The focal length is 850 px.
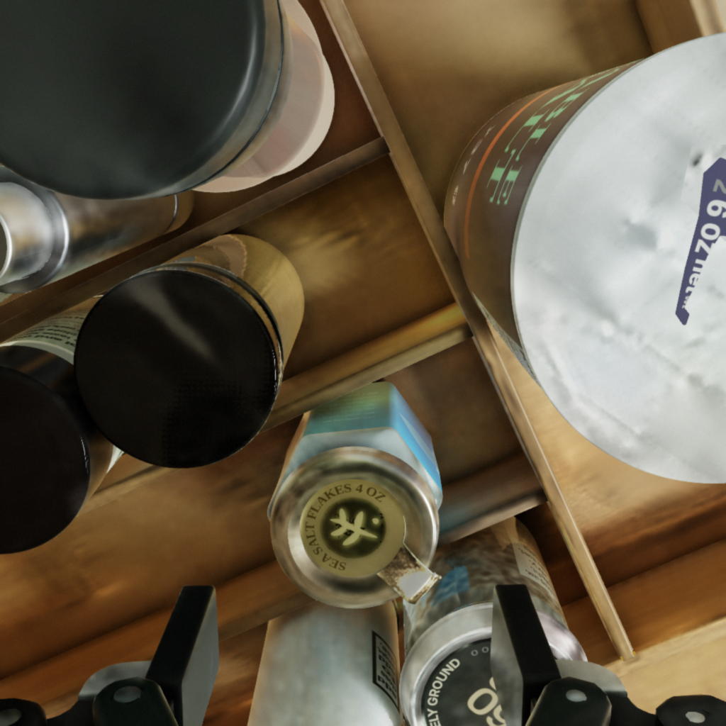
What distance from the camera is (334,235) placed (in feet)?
0.980

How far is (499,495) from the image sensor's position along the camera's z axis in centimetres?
29.3

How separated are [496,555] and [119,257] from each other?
16.6 centimetres

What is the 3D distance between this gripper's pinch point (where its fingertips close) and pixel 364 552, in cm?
4.6

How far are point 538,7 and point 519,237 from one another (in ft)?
0.508

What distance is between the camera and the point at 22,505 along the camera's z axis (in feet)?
0.681

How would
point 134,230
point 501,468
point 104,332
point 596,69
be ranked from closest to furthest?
point 104,332
point 134,230
point 596,69
point 501,468

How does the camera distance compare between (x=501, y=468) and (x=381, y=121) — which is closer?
(x=381, y=121)

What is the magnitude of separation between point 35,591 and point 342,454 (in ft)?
0.549

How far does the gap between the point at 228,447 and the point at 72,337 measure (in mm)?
63

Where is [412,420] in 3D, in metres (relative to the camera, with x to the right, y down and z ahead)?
(0.018, 0.020, 0.298)

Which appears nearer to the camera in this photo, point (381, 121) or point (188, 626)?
point (188, 626)

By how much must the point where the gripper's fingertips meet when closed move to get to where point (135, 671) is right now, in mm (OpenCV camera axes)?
(-42, 1, -37)

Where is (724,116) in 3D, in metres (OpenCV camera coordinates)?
(0.065, -0.045, 0.154)

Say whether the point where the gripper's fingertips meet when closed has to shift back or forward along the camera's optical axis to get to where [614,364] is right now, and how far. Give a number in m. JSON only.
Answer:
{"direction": "back", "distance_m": 0.033}

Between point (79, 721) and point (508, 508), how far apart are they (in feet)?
0.551

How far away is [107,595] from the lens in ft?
1.093

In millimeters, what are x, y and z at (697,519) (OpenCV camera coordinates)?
(127, 59, 324)

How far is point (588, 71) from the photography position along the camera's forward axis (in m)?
0.285

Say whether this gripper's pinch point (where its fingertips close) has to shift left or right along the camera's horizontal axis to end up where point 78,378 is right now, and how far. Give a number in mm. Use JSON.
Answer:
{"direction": "left", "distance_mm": 67}

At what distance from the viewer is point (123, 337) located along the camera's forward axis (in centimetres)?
20.2

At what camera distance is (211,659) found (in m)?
0.186

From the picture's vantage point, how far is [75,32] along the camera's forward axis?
0.378ft

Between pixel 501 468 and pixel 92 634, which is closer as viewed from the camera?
pixel 501 468

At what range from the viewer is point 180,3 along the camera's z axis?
11.5cm

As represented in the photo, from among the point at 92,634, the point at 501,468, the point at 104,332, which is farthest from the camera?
the point at 92,634
